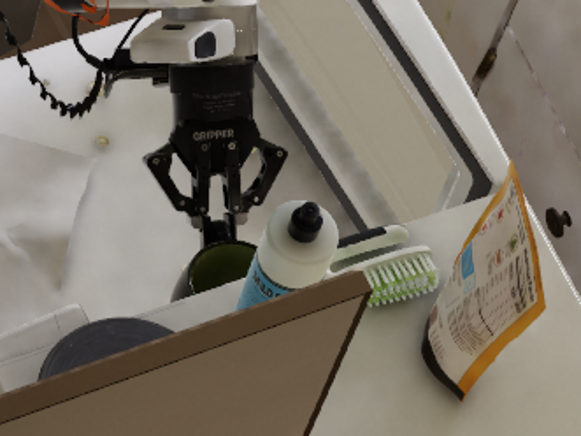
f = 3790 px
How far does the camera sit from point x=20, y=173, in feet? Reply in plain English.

Roughly 12.0 ft.

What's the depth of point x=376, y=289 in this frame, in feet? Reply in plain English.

I'd say 10.8 ft.

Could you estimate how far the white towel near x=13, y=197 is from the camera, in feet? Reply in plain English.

Roughly 11.9 ft.

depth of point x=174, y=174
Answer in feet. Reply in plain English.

Estimated at 12.1 ft.

